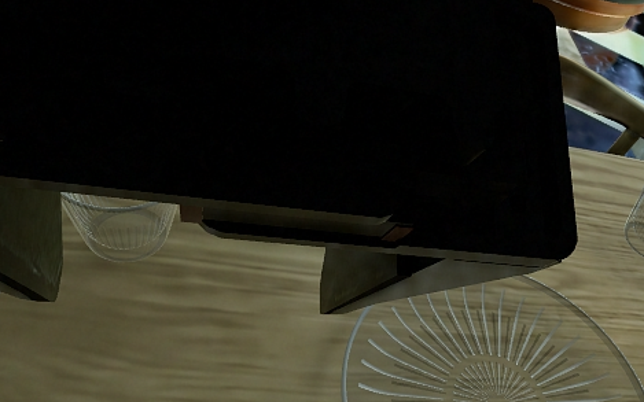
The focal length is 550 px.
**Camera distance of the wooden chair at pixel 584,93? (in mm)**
Approximately 789 mm.

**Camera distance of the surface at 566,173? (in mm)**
Approximately 90 mm.

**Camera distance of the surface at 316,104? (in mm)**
Approximately 65 mm.

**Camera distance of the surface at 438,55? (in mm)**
Approximately 71 mm.

